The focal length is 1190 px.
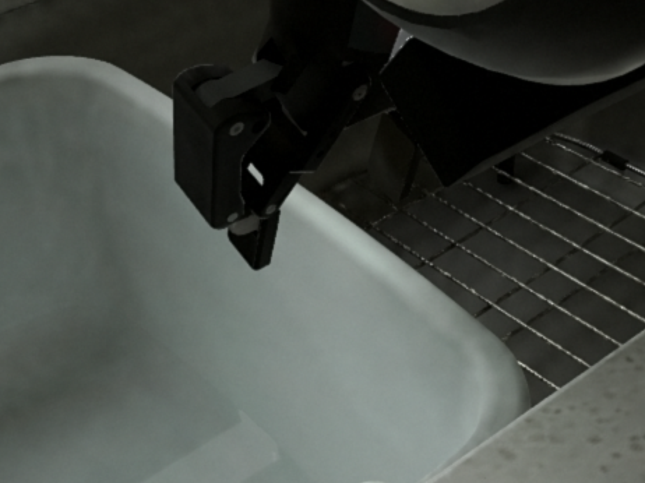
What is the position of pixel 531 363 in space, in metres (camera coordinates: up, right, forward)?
(-0.076, 0.130, 0.738)

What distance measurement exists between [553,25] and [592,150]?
0.696 m

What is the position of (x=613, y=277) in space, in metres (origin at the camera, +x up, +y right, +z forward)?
(-0.024, 0.195, 0.799)

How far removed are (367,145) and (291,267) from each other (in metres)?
0.344

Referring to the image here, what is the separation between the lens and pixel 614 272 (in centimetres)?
80.2

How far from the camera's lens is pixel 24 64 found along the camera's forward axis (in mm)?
629

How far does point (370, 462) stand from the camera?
0.535m

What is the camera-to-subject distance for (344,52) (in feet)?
1.244

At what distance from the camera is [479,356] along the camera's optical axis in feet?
1.450

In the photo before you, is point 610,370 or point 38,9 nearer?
point 610,370

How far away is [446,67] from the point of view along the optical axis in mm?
303

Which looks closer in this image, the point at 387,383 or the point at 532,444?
the point at 532,444

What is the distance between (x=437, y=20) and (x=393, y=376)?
1.015 feet

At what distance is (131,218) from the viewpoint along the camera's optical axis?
2.121ft

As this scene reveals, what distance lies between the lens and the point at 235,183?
41.0 centimetres

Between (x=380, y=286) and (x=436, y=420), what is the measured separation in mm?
59

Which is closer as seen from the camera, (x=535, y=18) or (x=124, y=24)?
(x=535, y=18)
